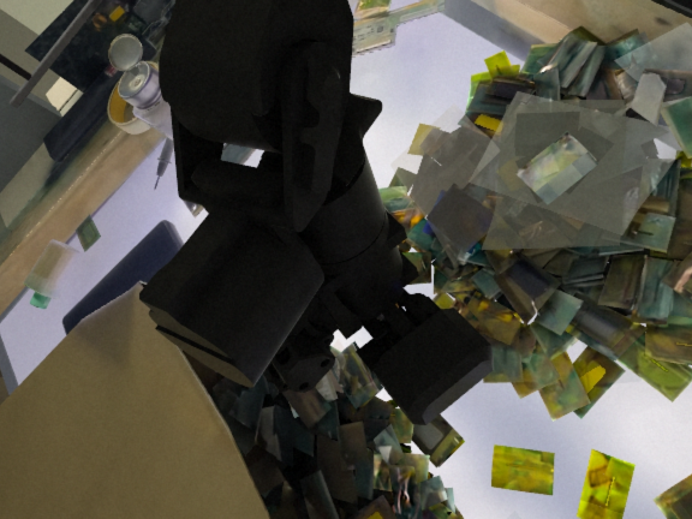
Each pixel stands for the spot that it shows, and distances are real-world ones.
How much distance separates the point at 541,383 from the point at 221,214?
248mm

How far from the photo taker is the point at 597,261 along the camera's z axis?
1.312 ft

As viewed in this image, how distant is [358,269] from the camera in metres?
0.327

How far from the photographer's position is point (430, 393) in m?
0.326

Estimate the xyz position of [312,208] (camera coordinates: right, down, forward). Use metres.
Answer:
(-0.014, -0.021, 0.254)

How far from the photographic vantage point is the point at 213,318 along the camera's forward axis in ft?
0.828

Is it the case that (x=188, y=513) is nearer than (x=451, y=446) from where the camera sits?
Yes

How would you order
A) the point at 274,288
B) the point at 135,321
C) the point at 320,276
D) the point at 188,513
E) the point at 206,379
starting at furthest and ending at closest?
the point at 206,379
the point at 135,321
the point at 188,513
the point at 320,276
the point at 274,288

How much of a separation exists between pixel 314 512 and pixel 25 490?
0.619 feet

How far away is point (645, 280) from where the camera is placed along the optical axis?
15.17 inches

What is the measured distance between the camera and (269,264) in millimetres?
265

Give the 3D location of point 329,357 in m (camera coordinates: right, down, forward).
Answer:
(-0.009, 0.055, 0.337)

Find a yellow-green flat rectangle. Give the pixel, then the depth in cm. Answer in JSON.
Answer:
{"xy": [507, 469], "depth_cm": 40.0}

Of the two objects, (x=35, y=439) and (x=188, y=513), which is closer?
(x=188, y=513)

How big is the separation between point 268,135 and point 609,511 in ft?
1.000

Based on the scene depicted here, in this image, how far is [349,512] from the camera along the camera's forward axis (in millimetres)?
429

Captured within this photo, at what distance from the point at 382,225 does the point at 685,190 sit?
219 millimetres

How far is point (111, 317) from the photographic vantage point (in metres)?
0.420
